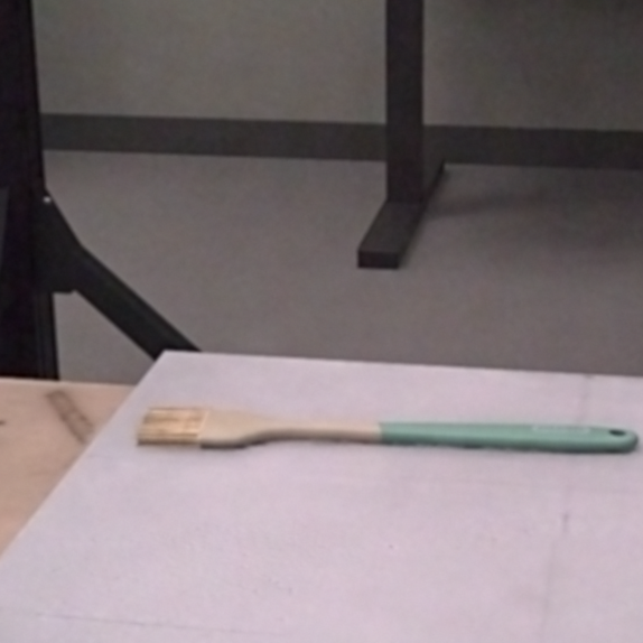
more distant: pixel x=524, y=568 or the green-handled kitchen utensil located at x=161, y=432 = The green-handled kitchen utensil located at x=161, y=432.
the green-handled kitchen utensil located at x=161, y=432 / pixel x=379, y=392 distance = 10.6 cm.
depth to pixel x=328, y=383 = 77.4 cm.
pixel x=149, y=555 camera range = 62.2 cm.
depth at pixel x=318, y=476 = 68.2 cm.
